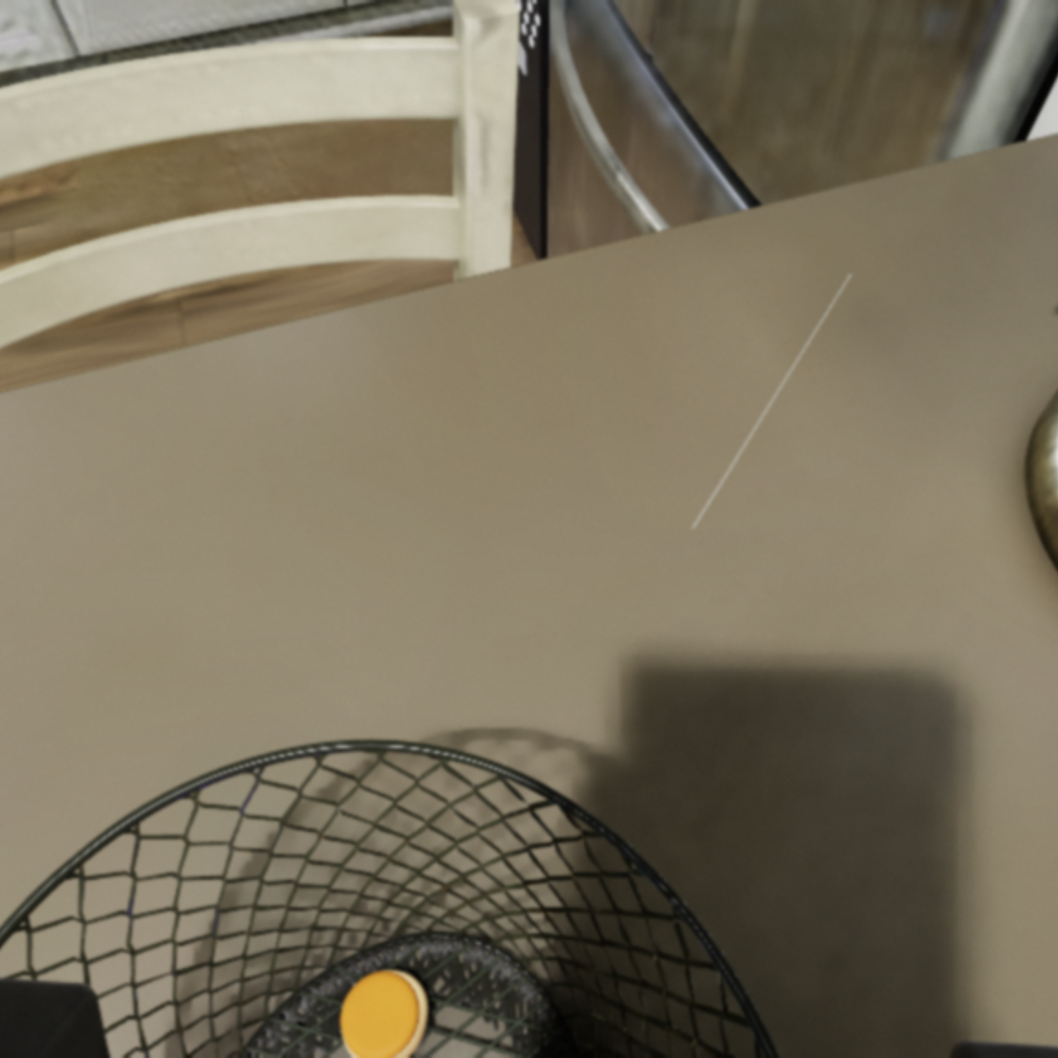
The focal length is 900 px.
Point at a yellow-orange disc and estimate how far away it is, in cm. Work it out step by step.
Location: (377, 1018)
Endpoints: (341, 1013), (427, 1013)
Span in pixels = 427 − 341 = 86 px
Physical span ≈ 2.5 cm
Depth = focal length × physical span / span in pixels = 900 × 2.5 / 86 = 26.2 cm
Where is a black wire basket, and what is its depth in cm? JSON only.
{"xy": [482, 972], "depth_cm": 26.8}
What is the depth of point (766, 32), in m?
0.707
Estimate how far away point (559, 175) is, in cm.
140.7
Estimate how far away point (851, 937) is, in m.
0.273
